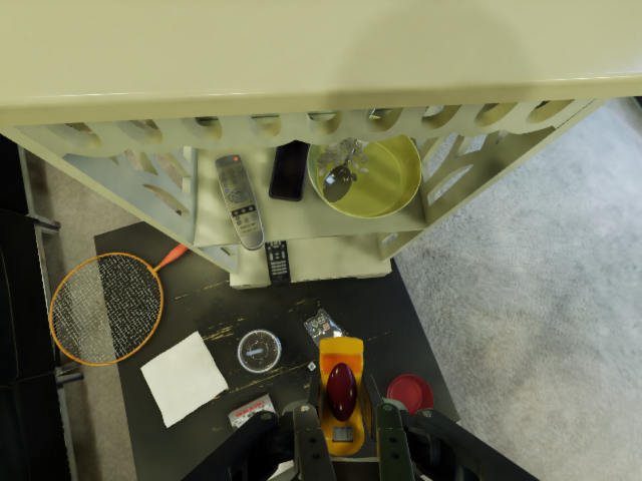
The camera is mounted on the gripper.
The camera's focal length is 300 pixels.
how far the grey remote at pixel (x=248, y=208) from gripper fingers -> 322 millimetres.
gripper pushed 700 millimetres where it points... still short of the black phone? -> No.
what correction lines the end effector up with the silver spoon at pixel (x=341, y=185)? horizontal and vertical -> Right by 21 millimetres, up by 182 millimetres.
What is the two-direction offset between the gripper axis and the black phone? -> Left by 68 millimetres, up by 203 millimetres.
